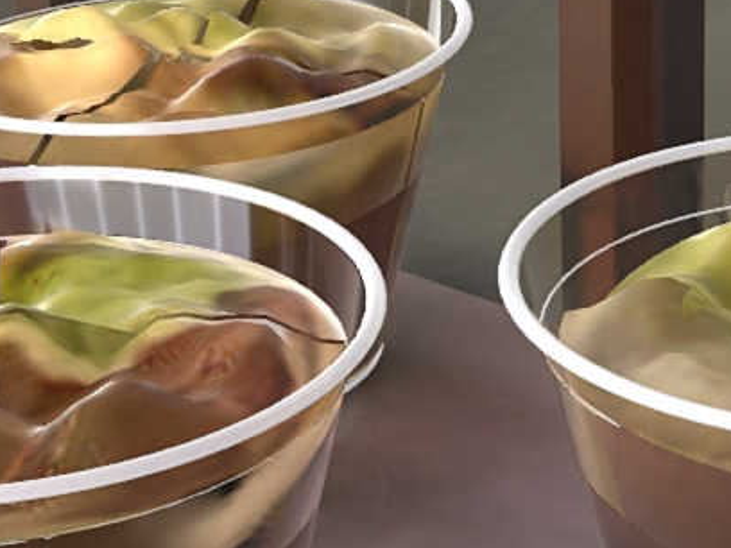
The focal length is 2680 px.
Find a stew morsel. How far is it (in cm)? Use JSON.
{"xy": [158, 276], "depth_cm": 51.9}
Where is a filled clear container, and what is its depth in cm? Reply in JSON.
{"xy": [556, 269], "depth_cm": 52.3}
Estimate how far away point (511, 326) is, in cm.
68.4
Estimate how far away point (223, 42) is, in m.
0.654
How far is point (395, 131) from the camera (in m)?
0.615
